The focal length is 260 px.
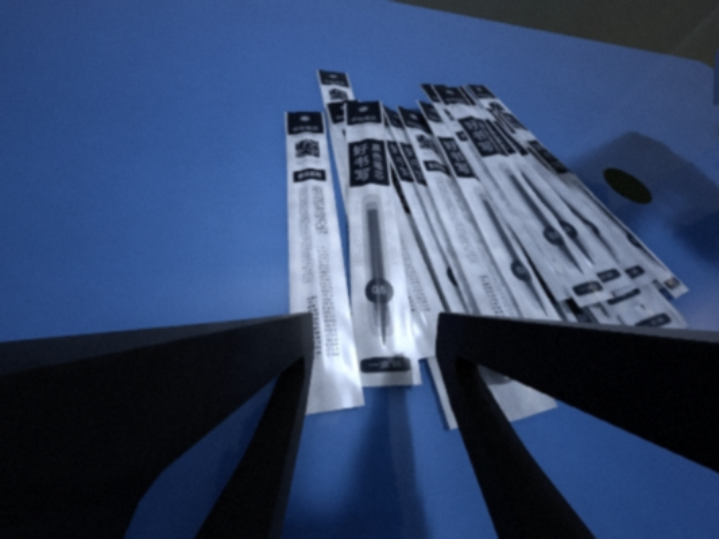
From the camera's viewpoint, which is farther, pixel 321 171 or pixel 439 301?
pixel 321 171

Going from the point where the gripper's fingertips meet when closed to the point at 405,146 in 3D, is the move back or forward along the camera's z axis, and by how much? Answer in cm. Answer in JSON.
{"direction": "forward", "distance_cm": 8.2}

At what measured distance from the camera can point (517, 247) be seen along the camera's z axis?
135 millimetres

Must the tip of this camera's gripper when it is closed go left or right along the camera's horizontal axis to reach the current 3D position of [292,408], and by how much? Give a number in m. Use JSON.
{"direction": "left", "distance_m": 0.020}

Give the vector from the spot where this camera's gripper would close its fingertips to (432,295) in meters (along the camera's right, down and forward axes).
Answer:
(0.028, -0.008, 0.036)

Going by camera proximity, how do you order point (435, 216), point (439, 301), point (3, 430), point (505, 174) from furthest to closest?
point (505, 174)
point (435, 216)
point (439, 301)
point (3, 430)

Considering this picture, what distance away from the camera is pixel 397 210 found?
0.135m

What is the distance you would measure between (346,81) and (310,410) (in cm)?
23.2

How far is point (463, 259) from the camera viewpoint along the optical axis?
119 millimetres

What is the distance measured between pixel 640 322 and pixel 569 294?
0.140 feet

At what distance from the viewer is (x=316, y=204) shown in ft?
0.428

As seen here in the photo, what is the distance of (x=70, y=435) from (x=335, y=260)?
0.105 metres

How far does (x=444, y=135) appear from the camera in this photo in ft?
0.549

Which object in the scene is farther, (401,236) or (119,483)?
(401,236)

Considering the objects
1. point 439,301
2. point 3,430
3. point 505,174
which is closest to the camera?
point 3,430

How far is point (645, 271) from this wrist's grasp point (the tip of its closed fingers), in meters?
0.158

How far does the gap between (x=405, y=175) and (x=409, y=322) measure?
89 millimetres

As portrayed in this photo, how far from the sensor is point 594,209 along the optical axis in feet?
0.567

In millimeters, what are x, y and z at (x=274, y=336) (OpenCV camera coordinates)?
(-14, 11, 42)

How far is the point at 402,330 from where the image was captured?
103 millimetres

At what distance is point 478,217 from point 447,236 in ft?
0.071

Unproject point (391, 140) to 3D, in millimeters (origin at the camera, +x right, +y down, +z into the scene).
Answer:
(21, -84, 164)

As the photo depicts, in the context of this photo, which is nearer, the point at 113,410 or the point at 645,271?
the point at 113,410

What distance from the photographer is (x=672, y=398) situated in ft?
0.074

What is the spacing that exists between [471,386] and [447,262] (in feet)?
0.236

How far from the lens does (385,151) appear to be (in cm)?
15.1

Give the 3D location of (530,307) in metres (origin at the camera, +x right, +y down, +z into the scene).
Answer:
(0.076, 0.016, 0.114)
